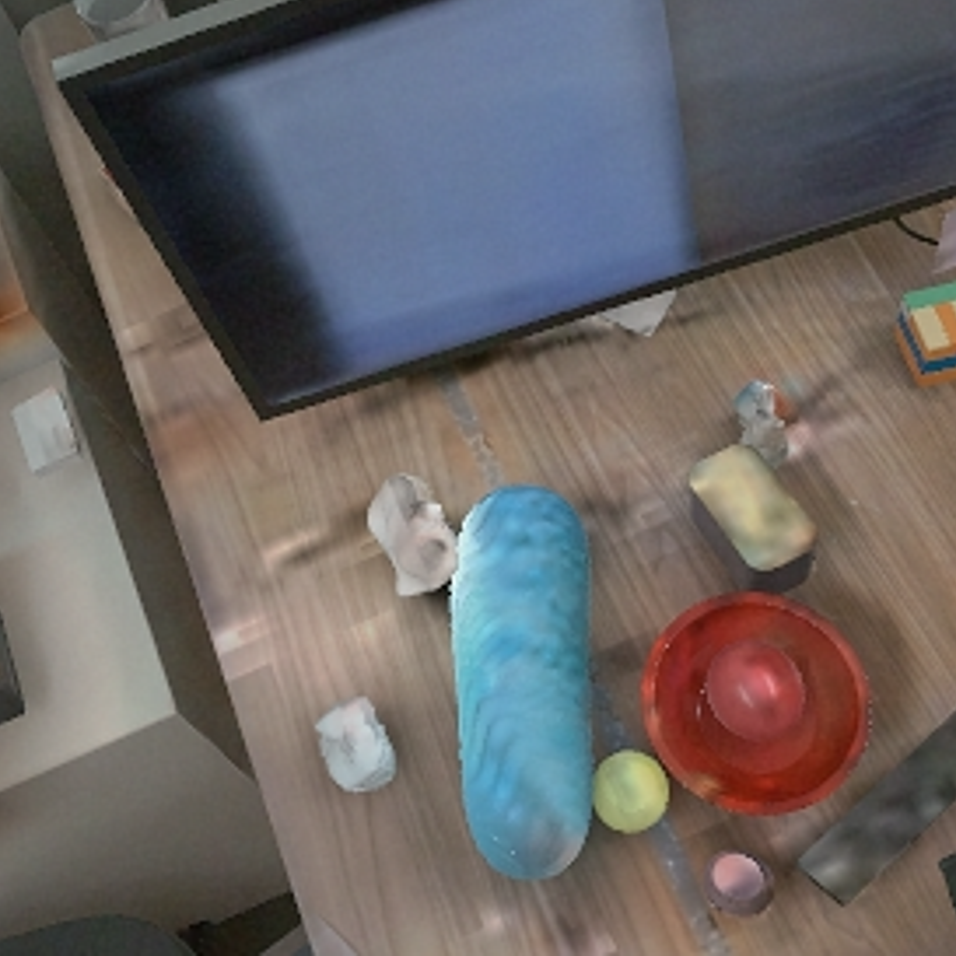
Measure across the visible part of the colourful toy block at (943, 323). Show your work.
Physical size ≈ 7.4 cm
Opposite edges: (935, 287), (955, 377)
Size in pixels = √((955 - 935)² + (377 - 287)²) = 92 px
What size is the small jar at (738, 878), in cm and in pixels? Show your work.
Physical size ≈ 4.8 cm
Opposite edges: (738, 850), (738, 920)
Size in pixels = 920 - 850 = 70 px
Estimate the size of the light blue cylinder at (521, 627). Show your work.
Physical size ≈ 29.0 cm
Opposite edges: (519, 483), (526, 878)
Size in pixels = √((526 - 519)² + (878 - 483)²) = 395 px
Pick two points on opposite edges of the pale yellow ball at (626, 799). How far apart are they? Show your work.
Physical size ≈ 5.6 cm
Opposite edges: (617, 829), (642, 753)
Size in pixels = √((642 - 617)² + (829 - 753)²) = 80 px
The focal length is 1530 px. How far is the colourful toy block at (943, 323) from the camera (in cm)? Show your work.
Depth = focal length · physical size / size in pixels = 1530 · 7.4 / 92 = 123.1 cm
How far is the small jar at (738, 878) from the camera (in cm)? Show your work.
Depth = focal length · physical size / size in pixels = 1530 · 4.8 / 70 = 104.9 cm
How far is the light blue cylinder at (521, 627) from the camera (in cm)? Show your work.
Depth = focal length · physical size / size in pixels = 1530 · 29.0 / 395 = 112.3 cm
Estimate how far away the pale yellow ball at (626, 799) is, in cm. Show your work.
Depth = focal length · physical size / size in pixels = 1530 · 5.6 / 80 = 107.1 cm
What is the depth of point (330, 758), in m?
1.136
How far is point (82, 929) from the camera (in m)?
1.515
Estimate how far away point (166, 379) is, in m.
1.361
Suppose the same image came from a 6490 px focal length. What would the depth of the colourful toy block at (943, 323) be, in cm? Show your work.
Depth = focal length · physical size / size in pixels = 6490 · 7.4 / 92 = 522.0 cm
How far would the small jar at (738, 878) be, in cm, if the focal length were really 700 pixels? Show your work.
Depth = focal length · physical size / size in pixels = 700 · 4.8 / 70 = 48.0 cm
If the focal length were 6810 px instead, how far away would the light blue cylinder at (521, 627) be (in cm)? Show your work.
Depth = focal length · physical size / size in pixels = 6810 · 29.0 / 395 = 500.0 cm
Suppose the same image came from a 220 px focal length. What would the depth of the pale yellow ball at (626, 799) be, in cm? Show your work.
Depth = focal length · physical size / size in pixels = 220 · 5.6 / 80 = 15.4 cm
